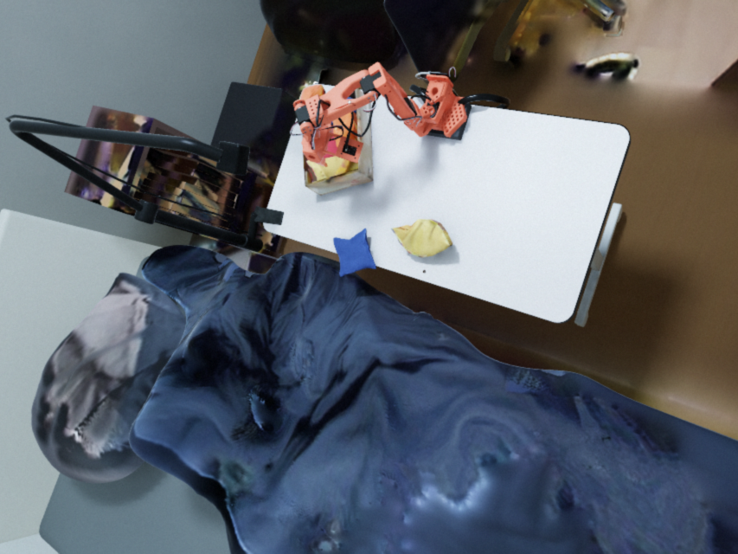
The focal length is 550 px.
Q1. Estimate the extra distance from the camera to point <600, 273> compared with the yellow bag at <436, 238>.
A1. approx. 15.2in

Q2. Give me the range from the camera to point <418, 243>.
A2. approx. 45.1in

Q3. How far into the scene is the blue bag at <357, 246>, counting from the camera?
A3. approx. 48.8in

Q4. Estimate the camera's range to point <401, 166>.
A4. approx. 49.1in

